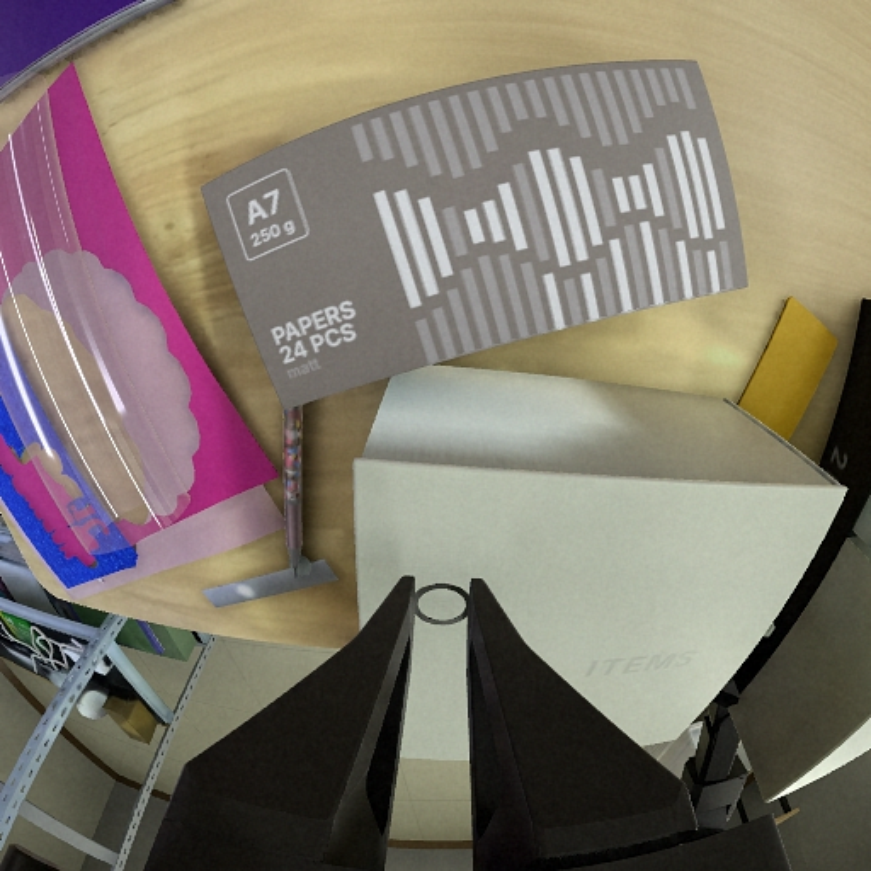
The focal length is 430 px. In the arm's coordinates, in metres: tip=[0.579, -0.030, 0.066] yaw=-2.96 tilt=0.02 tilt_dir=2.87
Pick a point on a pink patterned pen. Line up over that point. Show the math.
Pink patterned pen: at (291, 506)
Spot straight below the gripper: (442, 543)
Offset right in the picture ~ -0.084 m
Offset up in the picture ~ -0.055 m (measured parallel to the ground, though from here the point appears above the landing spot)
Picture right, in the arm's axes = (cos(yaw), sin(yaw)) = (cos(-2.96), sin(-2.96)) = (-0.984, -0.181)
Picture up, in the arm's axes = (-sin(yaw), cos(yaw)) = (0.181, -0.984)
Move = offset right * picture right + offset up * picture up = -0.084 * (-0.984, -0.181) + (-0.055) * (0.181, -0.984) = (0.073, 0.069) m
Target = tip + move = (0.579, -0.030) + (0.073, 0.069) = (0.652, 0.039) m
Distance to move = sqrt(0.073**2 + 0.069**2) = 0.100 m
Lined up already (within 0.02 m)? 0.100 >= 0.02, so no
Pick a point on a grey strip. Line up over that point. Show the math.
Grey strip: at (276, 582)
Spot straight below the gripper: (442, 543)
Offset right in the picture ~ -0.111 m
Offset up in the picture ~ -0.128 m
Picture right, in the arm's axes = (cos(yaw), sin(yaw)) = (cos(-2.96), sin(-2.96)) = (-0.984, -0.181)
Picture up, in the arm's axes = (-sin(yaw), cos(yaw)) = (0.181, -0.984)
Move = offset right * picture right + offset up * picture up = -0.111 * (-0.984, -0.181) + (-0.128) * (0.181, -0.984) = (0.086, 0.146) m
Target = tip + move = (0.579, -0.030) + (0.086, 0.146) = (0.665, 0.116) m
Distance to move = sqrt(0.086**2 + 0.146**2) = 0.169 m
Lined up already (within 0.02 m)? 0.169 >= 0.02, so no
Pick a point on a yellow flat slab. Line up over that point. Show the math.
Yellow flat slab: at (798, 341)
Spot straight below the gripper: (442, 543)
Offset right in the picture ~ 0.210 m
Offset up in the picture ~ 0.058 m
Picture right, in the arm's axes = (cos(yaw), sin(yaw)) = (cos(-2.96), sin(-2.96)) = (-0.984, -0.181)
Picture up, in the arm's axes = (-sin(yaw), cos(yaw)) = (0.181, -0.984)
Move = offset right * picture right + offset up * picture up = 0.210 * (-0.984, -0.181) + 0.058 * (0.181, -0.984) = (-0.196, -0.095) m
Target = tip + move = (0.579, -0.030) + (-0.196, -0.095) = (0.383, -0.125) m
Distance to move = sqrt((-0.196)**2 + (-0.095)**2) = 0.218 m
Lined up already (within 0.02 m)? 0.218 >= 0.02, so no
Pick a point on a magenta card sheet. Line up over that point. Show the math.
Magenta card sheet: at (111, 223)
Spot straight below the gripper: (442, 543)
Offset right in the picture ~ -0.184 m
Offset up in the picture ~ 0.111 m
Picture right, in the arm's axes = (cos(yaw), sin(yaw)) = (cos(-2.96), sin(-2.96)) = (-0.984, -0.181)
Picture up, in the arm's axes = (-sin(yaw), cos(yaw)) = (0.181, -0.984)
Move = offset right * picture right + offset up * picture up = -0.184 * (-0.984, -0.181) + 0.111 * (0.181, -0.984) = (0.201, -0.076) m
Target = tip + move = (0.579, -0.030) + (0.201, -0.076) = (0.780, -0.106) m
Distance to move = sqrt(0.201**2 + (-0.076)**2) = 0.215 m
Lined up already (within 0.02 m)? 0.215 >= 0.02, so no
